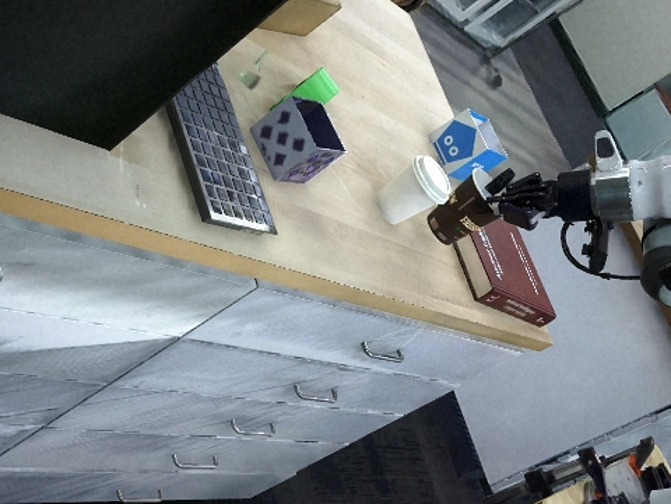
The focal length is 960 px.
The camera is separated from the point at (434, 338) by 1.55 meters.
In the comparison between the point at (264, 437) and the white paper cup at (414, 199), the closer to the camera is the white paper cup at (414, 199).
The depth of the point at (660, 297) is 1.35 meters.
